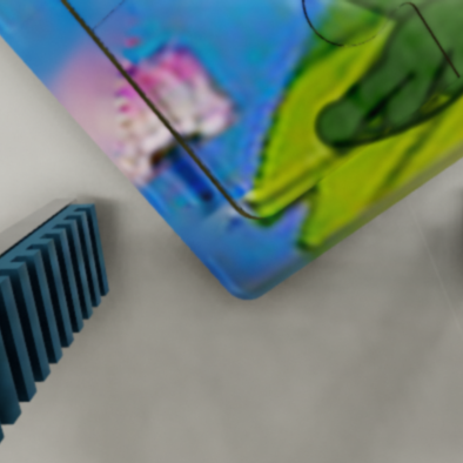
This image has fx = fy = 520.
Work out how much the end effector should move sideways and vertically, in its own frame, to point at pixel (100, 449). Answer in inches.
1.7 in to the left / 2.2 in down
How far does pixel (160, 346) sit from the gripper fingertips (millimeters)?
39 mm
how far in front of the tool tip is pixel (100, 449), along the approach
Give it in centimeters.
1.0 cm
